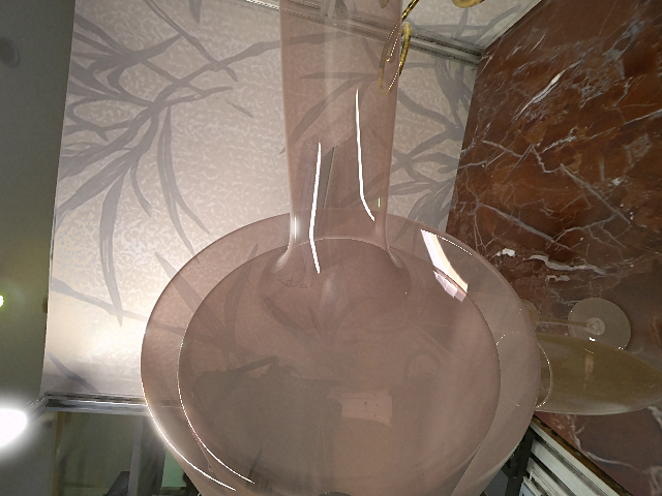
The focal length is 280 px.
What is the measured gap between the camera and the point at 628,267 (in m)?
0.33

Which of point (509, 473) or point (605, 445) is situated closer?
point (605, 445)

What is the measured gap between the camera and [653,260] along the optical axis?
12.08 inches

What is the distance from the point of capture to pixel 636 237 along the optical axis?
0.33m

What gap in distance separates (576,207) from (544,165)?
0.10 metres

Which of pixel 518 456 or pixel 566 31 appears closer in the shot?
pixel 518 456

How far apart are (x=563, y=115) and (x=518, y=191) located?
128 mm

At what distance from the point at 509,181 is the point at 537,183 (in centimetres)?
6.6

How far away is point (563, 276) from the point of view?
1.322ft

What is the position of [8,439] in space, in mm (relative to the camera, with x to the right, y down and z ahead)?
(-632, 376, 555)

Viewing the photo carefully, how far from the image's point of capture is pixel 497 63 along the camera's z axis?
623 millimetres

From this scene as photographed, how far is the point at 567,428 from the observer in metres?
0.37

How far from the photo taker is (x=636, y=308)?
0.32m

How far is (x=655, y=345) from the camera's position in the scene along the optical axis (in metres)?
0.29

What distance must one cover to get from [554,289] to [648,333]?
115mm

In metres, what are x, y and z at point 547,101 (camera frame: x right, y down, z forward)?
(0.363, -0.245, 0.474)

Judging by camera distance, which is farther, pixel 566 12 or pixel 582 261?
pixel 566 12
